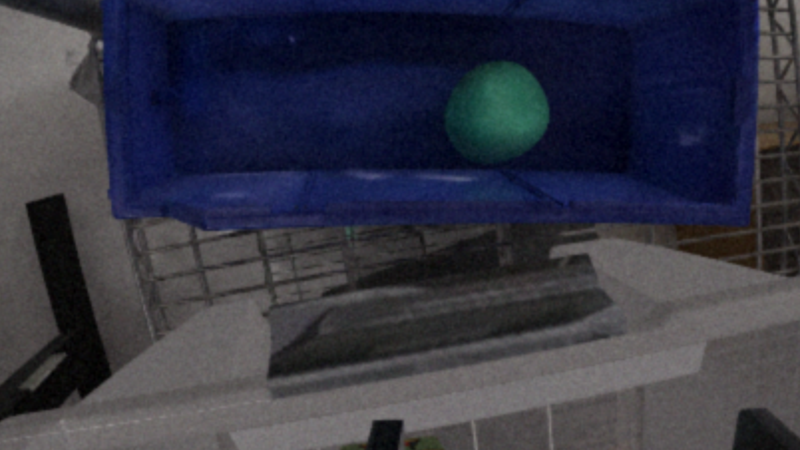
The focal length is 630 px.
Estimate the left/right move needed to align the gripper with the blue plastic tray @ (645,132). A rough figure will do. 11 centimetres to the right
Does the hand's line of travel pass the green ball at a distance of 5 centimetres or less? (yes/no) No
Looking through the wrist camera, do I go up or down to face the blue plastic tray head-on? Up
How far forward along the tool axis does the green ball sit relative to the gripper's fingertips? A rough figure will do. Around 22 centimetres
